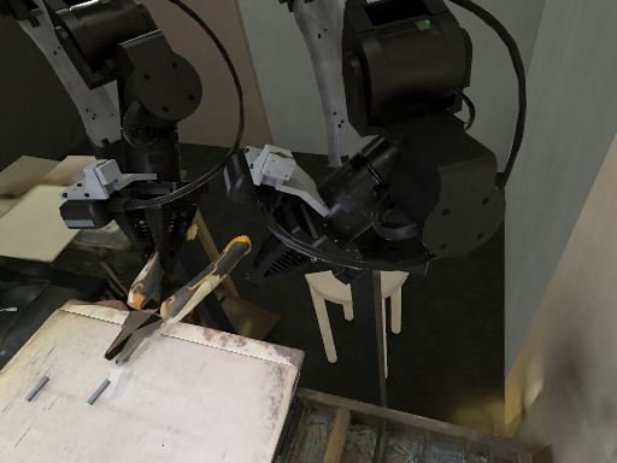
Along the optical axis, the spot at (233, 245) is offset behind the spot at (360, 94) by 6 inches.
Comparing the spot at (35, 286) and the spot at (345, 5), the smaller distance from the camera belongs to the spot at (345, 5).
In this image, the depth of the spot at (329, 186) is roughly 12 inches.
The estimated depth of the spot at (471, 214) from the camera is 9 inches.
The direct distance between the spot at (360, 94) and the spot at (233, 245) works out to 9 inches.
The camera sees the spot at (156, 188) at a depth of 15 inches.
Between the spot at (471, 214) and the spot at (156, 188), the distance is 12 inches.
